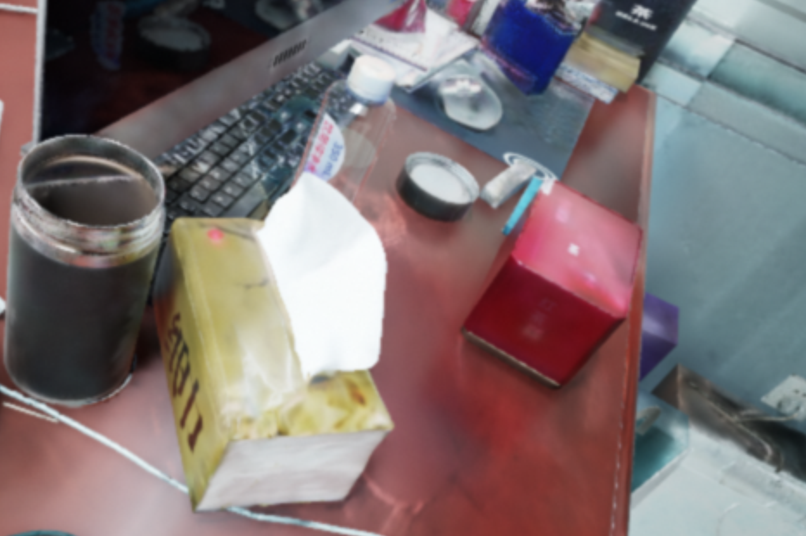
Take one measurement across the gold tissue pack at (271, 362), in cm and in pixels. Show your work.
Real size: about 18.7 cm
Opposite edges: (245, 218), (298, 503)
Size in the image = sqrt((298 - 245)^2 + (503 - 218)^2) = 290 px
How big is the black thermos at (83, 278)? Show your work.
Real size: about 16.8 cm
Opposite edges: (76, 407), (92, 135)
Size in the image = sqrt((92 - 76)^2 + (407 - 135)^2) = 272 px
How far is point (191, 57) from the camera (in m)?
0.509
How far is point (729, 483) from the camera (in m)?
1.348
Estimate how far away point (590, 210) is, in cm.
64.6
